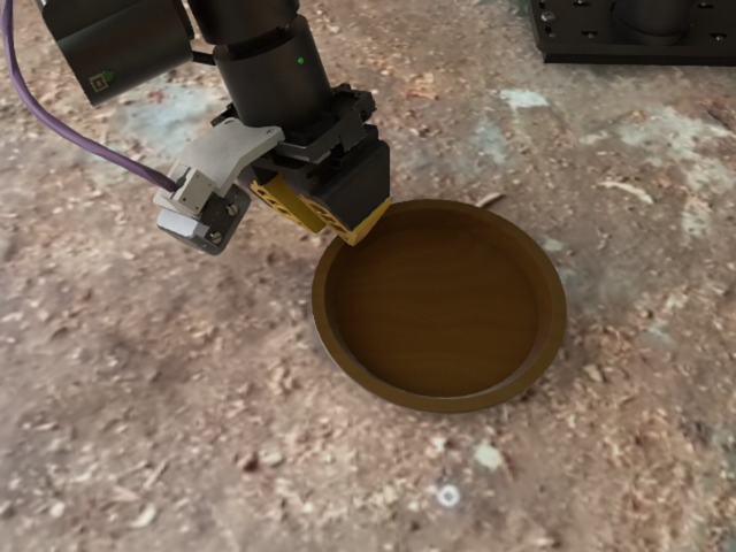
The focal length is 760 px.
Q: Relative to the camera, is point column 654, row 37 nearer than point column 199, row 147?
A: Nope.
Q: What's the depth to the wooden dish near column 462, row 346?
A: About 18.9 inches.
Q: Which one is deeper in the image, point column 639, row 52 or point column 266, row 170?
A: Point column 639, row 52.
